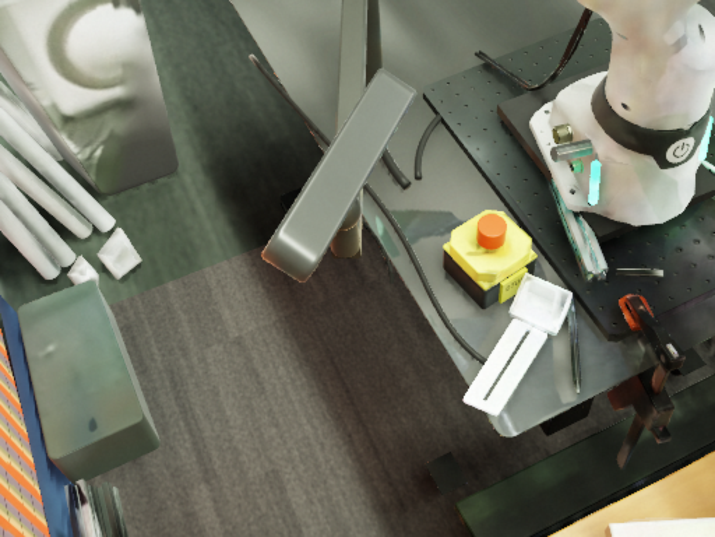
Tell me which of the point at (296, 347) and the white bracket at (541, 301) is more distant from the lens.
Answer: The point at (296, 347).
What is the true 3D distance from the stop button at (499, 265) to the pen at (577, 364)?
Answer: About 13.7 centimeters.
Could you figure out which of the pen at (577, 364) and the point at (366, 305) is farther away?
Answer: The point at (366, 305).
Length of the straight line joining the point at (458, 425) and the white bracket at (541, 301)?
Answer: About 75.4 centimeters.
What's the distance to the stop button at (499, 265) from the camera position?
Answer: About 97.0 centimeters.
What's the depth to the point at (337, 164)?
Answer: About 55.8 centimeters.
What's the straight distance from the point at (337, 164) over to the point at (296, 347)?
Answer: About 130.4 centimeters.
Compared with the point at (522, 182), is the point at (458, 425) farther from the camera?
Answer: Yes.
